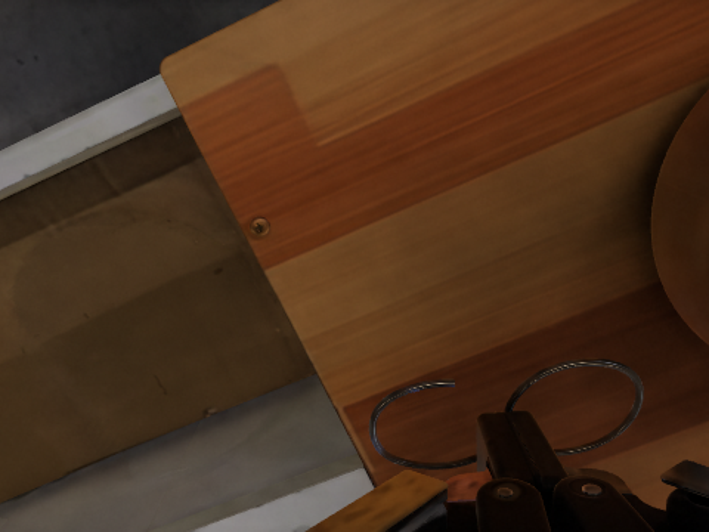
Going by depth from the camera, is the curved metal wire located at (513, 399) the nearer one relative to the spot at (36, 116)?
Yep
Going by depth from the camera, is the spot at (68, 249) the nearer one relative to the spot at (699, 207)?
Nope
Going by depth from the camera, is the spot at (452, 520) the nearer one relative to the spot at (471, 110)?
Yep
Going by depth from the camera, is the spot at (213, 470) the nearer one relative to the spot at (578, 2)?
Nope
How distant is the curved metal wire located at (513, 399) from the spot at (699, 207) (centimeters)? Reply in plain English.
The Euclidean distance from the spot at (699, 207) to the curved metal wire located at (513, 399) measures 7.6 cm.
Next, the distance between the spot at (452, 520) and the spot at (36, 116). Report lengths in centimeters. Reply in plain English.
The actual distance between the spot at (452, 520) and the spot at (36, 116) is close to 81.2 cm.
